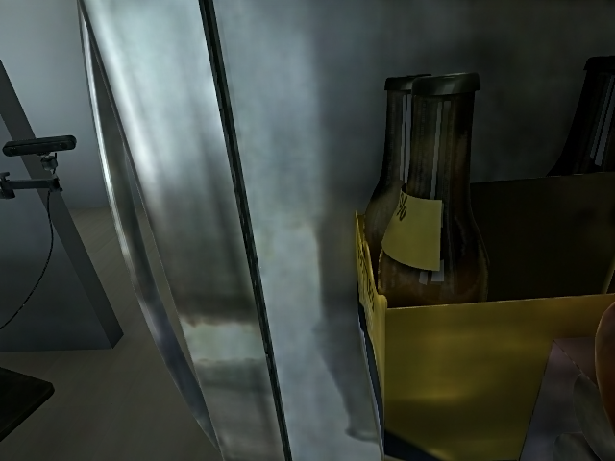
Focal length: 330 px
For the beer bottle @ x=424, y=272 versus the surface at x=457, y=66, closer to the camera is the beer bottle @ x=424, y=272.
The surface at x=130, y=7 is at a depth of 25 centimeters.
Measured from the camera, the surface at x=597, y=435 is 16 centimeters away.
